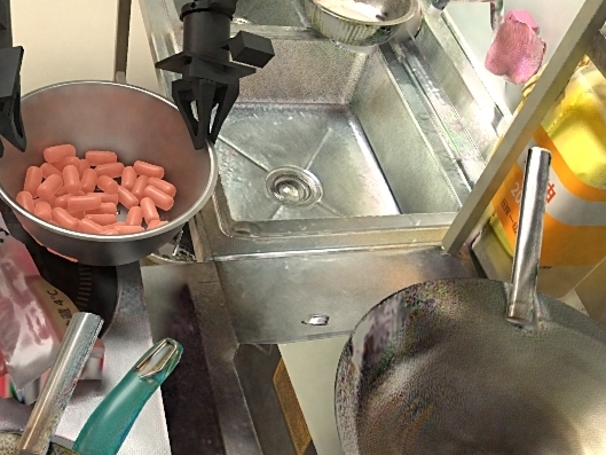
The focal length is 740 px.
### What depth would a depth sensor at the camera report for the spot at pixel (85, 339)? Tell me briefly.
Roughly 610 mm from the viewpoint.

### The spot at pixel (368, 348) to the steel colander at (352, 10), how far? Tell me briefly.
About 1102 mm.

### What distance separates the spot at pixel (124, 142) from the camera? Tell me briefly.
Looks like 950 mm.

### How far from the spot at pixel (495, 328) is the spot at pixel (124, 142)? Answer in a sentence.
I'd say 513 mm.

### Judge whether the steel colander at (352, 10) lies more than 4000 mm away from the camera. Write 1 for yes and 0 for no.
0

